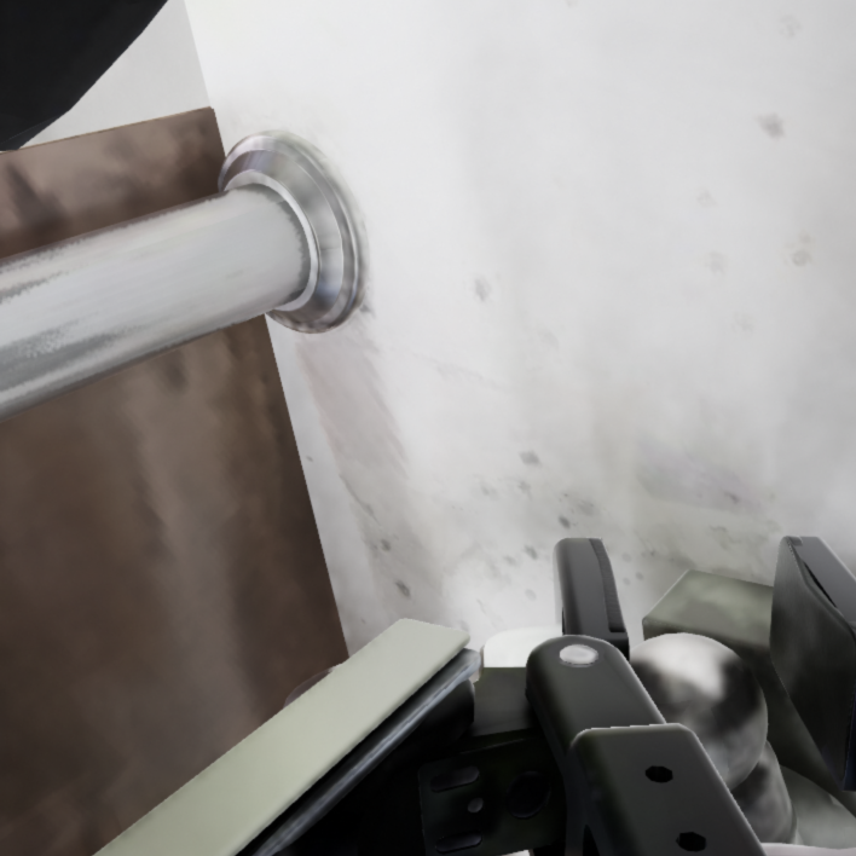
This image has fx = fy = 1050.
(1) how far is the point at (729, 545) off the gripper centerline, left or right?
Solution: 1.3 centimeters right
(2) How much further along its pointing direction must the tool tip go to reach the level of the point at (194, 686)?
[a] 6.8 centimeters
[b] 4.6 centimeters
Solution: [a] 6.8 centimeters
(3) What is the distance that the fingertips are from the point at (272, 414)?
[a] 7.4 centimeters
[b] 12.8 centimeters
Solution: [b] 12.8 centimeters
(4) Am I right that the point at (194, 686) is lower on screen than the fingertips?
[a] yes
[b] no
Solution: [a] yes
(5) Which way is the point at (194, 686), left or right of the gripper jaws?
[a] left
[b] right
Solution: [a] left
